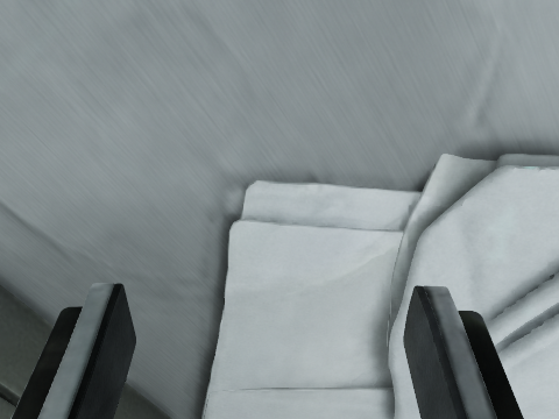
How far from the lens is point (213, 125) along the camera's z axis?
8.75 inches

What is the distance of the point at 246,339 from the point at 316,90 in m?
0.14

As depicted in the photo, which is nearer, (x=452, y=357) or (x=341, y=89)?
(x=452, y=357)

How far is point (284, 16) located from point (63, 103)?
0.09 metres

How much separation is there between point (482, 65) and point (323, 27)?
0.06 m

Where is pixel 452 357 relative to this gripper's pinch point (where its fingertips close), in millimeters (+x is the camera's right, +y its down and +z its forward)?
(35, 9, -30)

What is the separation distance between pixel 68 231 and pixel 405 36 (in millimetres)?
170

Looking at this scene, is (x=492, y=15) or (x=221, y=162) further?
(x=221, y=162)

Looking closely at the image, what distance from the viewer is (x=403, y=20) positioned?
199 mm

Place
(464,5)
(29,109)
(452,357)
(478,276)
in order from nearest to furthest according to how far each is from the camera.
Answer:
1. (452,357)
2. (464,5)
3. (29,109)
4. (478,276)

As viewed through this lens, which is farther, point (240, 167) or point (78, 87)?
point (240, 167)

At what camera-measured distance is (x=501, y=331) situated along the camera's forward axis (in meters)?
0.25

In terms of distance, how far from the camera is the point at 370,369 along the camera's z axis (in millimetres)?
301

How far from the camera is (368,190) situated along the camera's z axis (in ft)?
0.78

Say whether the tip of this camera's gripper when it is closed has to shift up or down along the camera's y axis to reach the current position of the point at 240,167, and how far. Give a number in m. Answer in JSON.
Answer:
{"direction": "up", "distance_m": 0.038}

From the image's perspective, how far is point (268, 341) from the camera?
287mm

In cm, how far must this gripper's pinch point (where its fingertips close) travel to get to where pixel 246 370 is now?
17.9

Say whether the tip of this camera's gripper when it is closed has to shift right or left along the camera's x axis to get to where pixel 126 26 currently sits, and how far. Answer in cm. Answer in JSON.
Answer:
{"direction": "left", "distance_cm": 5.4}

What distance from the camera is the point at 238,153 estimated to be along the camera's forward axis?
23.0 cm

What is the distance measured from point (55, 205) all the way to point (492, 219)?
0.19 meters

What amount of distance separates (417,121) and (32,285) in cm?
20.0

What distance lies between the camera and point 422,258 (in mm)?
244

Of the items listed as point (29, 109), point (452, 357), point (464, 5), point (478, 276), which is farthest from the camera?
point (478, 276)

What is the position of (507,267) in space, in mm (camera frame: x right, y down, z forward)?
(101, 26, 243)

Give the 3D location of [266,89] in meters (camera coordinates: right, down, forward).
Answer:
(-0.005, -0.047, 0.214)

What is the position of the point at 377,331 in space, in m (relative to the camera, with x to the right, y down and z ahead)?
(0.051, 0.063, 0.283)

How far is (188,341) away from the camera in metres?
0.30
